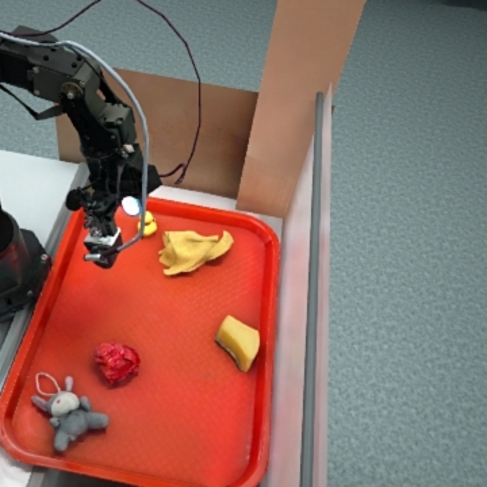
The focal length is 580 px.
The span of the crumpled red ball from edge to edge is 50 mm.
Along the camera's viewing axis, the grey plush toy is 626 mm out.
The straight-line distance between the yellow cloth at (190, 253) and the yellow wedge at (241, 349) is 154 mm.
